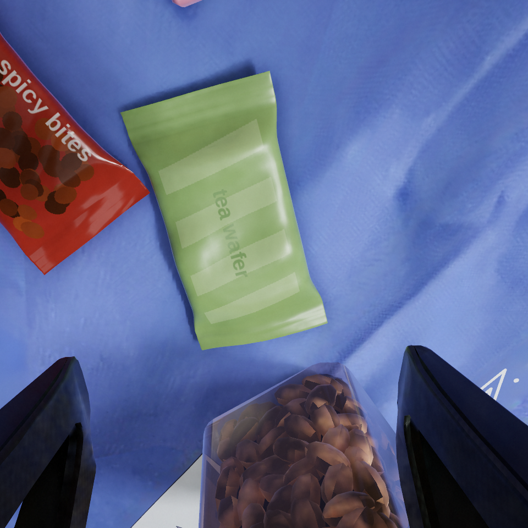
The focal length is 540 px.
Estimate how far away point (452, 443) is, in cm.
7.4
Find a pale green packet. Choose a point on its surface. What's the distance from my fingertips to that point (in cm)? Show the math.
Where the fingertips would meet: at (236, 380), depth ≈ 10.1 cm
Pale green packet: at (190, 142), depth ≈ 19.0 cm
Ahead = object depth - fingertip depth = 19.0 - 10.1 = 8.9 cm
Right of the fingertips ≈ -1.4 cm
Down from the fingertips ≈ -6.5 cm
Straight-line distance = √(ahead² + right² + down²) = √(8.9² + (-1.4)² + (-6.5)²) = 11.1 cm
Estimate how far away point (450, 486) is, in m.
0.088
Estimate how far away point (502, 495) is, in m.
0.061
